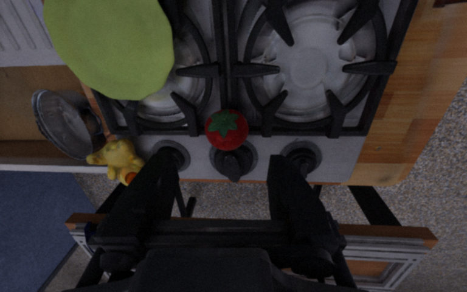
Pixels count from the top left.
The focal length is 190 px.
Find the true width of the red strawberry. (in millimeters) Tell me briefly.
39 millimeters or so.
